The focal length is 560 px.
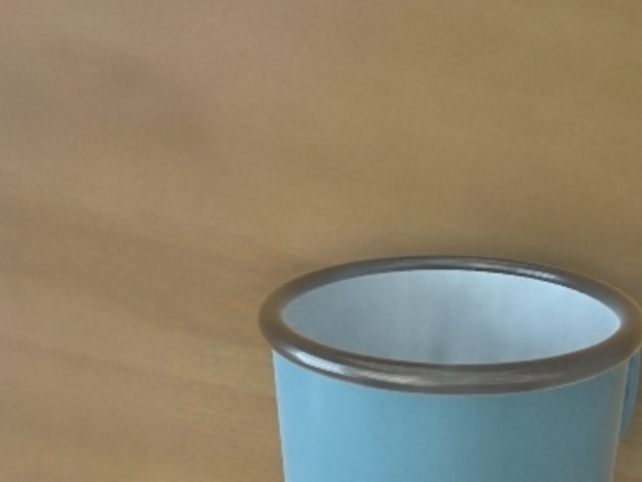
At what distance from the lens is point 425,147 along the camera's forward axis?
17.4cm

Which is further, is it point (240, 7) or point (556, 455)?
point (240, 7)

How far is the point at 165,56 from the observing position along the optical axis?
7.34 inches

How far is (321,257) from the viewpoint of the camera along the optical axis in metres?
0.185

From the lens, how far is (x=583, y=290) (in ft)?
0.461

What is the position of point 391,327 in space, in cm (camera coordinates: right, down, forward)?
(2.3, 2.7, 17.5)

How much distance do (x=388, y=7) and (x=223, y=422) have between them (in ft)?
0.475

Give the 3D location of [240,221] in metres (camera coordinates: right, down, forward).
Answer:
(-0.024, -0.006, 0.189)

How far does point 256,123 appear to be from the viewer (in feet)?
0.603

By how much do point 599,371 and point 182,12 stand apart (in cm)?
15.7

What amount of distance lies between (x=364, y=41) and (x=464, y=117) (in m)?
0.038

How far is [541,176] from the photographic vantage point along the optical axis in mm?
168

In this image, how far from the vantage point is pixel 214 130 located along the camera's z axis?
186 mm

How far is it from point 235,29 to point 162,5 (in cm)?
2.3

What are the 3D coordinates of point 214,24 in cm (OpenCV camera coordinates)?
(-3.0, -6.5, 18.2)

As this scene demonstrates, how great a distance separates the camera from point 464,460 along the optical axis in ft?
0.315

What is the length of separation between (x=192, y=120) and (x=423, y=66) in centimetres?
7.4

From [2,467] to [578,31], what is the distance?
24.0 cm

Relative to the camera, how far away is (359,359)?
0.098 meters
